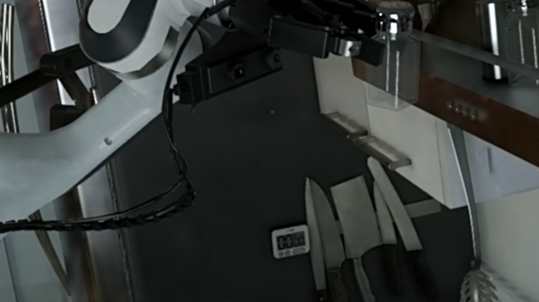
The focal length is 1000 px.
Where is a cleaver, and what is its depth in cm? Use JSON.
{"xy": [349, 214], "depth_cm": 215.2}
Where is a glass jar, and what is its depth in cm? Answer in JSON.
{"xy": [396, 77], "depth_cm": 90.7}
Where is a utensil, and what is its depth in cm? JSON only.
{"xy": [454, 132], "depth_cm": 142.3}
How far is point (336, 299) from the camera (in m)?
2.176
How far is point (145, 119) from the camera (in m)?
1.115
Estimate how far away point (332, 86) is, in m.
1.985
